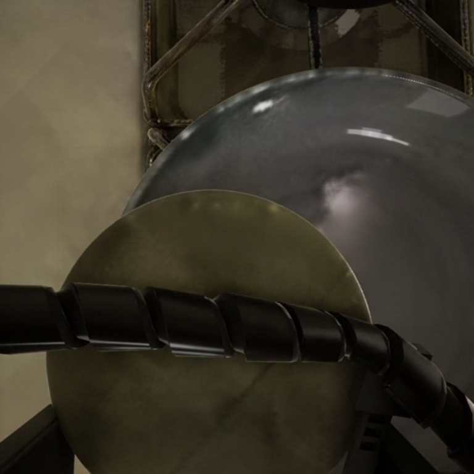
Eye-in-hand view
distance left right from fingers to the grate seen at column 154, row 72? (Unit: inches)
Answer:
1.5 in to the left
Up or down in my own frame, to aim at the grate seen at column 154, row 72?
Answer:
up
Along the approach vector, what's the offset from the TCP to the grate seen at column 154, row 72? (Unit: inches)
Answer:
2.9 in
